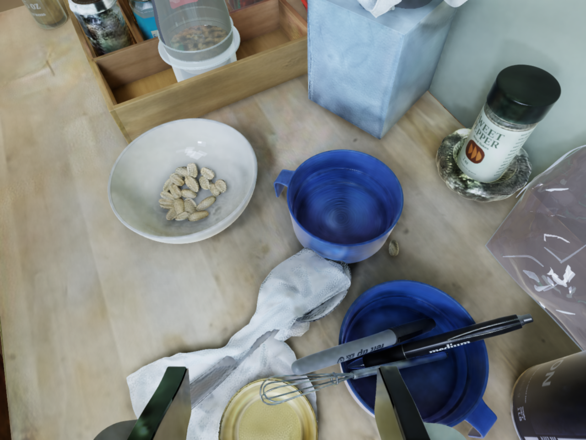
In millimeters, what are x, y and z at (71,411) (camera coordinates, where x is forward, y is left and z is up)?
(305, 180, -156)

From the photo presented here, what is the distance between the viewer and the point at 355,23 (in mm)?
349

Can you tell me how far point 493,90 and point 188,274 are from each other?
0.32 m

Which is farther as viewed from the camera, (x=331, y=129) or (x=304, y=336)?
(x=331, y=129)

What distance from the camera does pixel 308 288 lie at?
0.32m

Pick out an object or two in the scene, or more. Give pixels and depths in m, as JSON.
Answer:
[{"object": "black pen", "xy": [442, 339], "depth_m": 0.278}, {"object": "blue bowl", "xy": [330, 208], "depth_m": 0.388}, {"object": "small glass dish", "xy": [457, 178], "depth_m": 0.373}]

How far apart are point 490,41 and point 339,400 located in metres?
0.37

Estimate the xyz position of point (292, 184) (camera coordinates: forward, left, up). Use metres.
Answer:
(0.359, 0.000, 0.034)

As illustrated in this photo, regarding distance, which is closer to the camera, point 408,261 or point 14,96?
point 408,261

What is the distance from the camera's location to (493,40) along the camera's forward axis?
0.37 meters

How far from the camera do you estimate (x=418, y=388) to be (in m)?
0.30

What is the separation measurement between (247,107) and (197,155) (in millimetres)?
106

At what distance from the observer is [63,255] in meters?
0.38

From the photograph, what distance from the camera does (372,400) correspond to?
0.30 meters

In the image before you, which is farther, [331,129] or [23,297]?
[331,129]

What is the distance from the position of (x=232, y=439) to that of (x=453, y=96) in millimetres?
431

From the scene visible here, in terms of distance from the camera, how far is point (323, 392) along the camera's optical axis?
0.30 m

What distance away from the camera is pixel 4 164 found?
44.0cm
